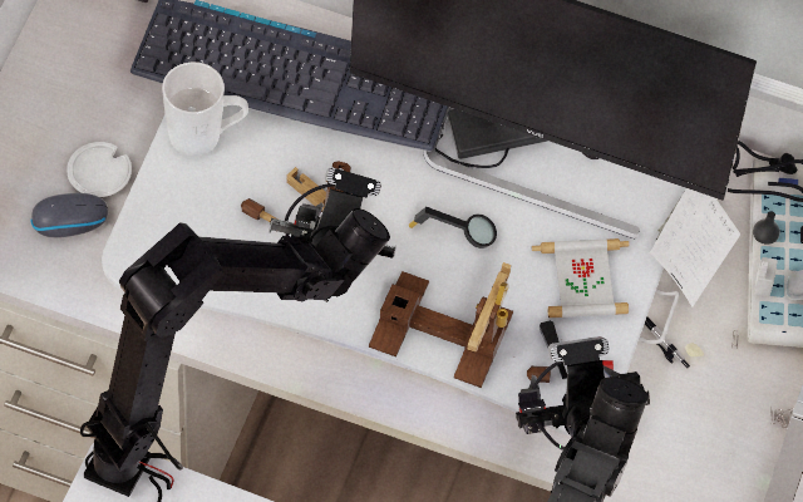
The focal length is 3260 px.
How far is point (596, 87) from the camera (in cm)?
430.5
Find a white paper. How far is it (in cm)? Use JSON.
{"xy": [675, 247], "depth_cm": 444.5}
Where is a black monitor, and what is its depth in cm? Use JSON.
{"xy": [523, 68], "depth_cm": 433.2}
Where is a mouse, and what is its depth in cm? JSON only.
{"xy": [59, 220], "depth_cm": 447.5}
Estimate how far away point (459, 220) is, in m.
4.44
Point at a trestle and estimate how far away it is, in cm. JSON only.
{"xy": [472, 362], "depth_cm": 435.3}
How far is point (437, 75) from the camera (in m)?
4.42
